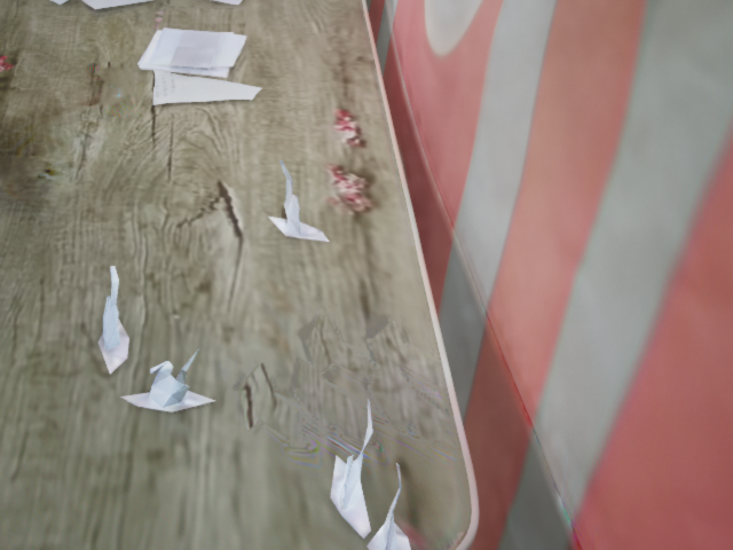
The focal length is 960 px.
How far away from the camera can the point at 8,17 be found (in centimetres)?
104.3

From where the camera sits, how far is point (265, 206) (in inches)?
31.76

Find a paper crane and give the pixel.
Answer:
(357, 516)

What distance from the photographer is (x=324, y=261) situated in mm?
756

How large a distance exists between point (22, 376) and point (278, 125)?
370mm

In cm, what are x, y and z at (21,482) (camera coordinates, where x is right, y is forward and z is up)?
(-20.8, 57.5, -12.5)

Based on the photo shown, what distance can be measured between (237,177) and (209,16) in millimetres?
322

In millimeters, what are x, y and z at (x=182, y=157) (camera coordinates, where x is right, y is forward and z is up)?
(-165, 856, 105)

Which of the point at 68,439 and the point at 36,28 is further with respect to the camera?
the point at 36,28

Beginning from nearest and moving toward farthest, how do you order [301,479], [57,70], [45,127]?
[301,479] < [45,127] < [57,70]

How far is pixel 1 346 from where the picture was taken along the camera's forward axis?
66.1cm

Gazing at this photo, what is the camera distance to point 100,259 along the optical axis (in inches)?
29.12

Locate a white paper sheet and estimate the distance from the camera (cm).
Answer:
(165,89), 93.8 cm

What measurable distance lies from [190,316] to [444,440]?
209 millimetres

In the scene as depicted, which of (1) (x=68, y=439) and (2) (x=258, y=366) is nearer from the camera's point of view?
(1) (x=68, y=439)

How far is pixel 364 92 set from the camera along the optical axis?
0.968 m

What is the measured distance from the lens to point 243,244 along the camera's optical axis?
76.6 centimetres

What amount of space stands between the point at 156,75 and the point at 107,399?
43.6 centimetres

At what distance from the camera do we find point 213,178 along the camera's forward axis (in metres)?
0.834
